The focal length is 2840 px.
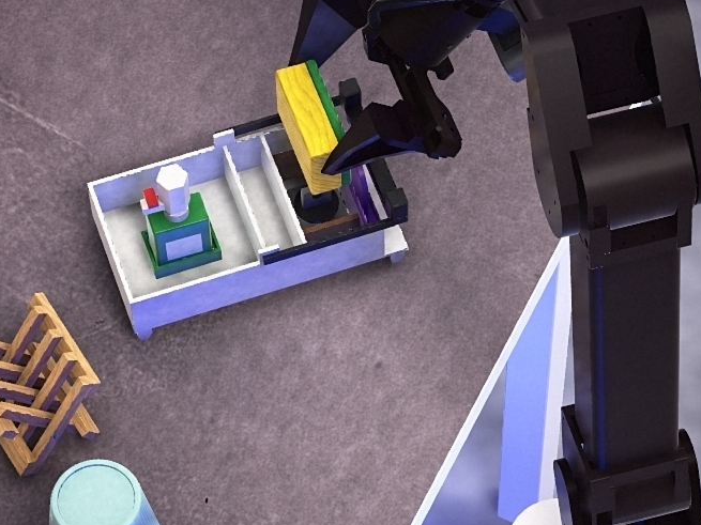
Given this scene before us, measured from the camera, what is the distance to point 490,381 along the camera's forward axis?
1859 mm

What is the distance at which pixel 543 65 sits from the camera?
1.45m

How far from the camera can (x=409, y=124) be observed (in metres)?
1.73

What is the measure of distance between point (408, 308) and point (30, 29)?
352 mm

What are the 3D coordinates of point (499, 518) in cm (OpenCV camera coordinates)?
(13.9, 23.8, 264.2)

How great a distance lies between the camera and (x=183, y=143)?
1.95 meters

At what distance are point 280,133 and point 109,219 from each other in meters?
0.13

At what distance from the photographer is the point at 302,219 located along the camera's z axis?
1885 mm

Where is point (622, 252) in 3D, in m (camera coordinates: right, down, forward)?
(0.144, -0.005, 1.505)

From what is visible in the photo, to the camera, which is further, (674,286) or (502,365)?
(502,365)

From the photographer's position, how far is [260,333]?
1873 millimetres

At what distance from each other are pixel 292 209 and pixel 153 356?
13.4 cm

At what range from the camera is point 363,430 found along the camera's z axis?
1.83m

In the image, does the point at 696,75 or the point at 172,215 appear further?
the point at 172,215

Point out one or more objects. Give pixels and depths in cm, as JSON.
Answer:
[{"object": "bottle", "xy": [184, 217], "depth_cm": 183.5}, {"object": "sponge", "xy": [305, 91], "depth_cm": 180.5}]

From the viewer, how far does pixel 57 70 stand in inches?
78.20

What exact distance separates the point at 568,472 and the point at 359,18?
1.096 ft

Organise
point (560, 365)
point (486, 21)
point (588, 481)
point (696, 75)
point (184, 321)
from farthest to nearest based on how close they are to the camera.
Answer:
point (560, 365)
point (184, 321)
point (486, 21)
point (588, 481)
point (696, 75)
